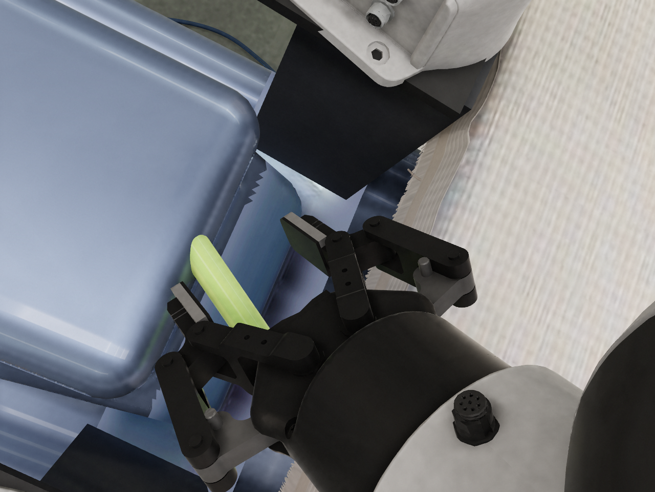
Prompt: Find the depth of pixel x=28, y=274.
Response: 34.9 centimetres

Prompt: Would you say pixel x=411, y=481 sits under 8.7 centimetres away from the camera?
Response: No

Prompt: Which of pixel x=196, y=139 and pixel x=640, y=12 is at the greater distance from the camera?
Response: Pixel x=640, y=12

